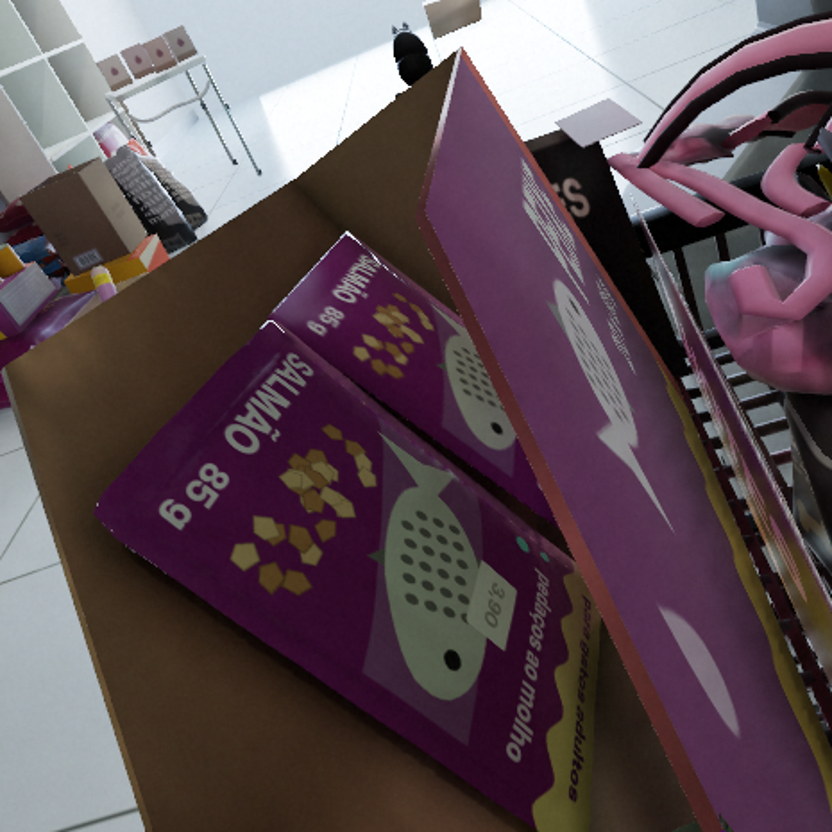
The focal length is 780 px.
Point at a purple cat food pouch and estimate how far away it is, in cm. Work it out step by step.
Location: (314, 471)
Endpoints: (174, 415), (594, 708)
Size in the image = √((594 − 174)² + (708 − 415)²) = 512 px
True size ≈ 13.7 cm
Distance from the camera = focal length × true size ÷ size in the image = 780 × 13.7 ÷ 512 = 20.9 cm
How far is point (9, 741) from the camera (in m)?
1.09
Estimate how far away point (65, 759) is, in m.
1.03
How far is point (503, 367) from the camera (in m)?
0.10
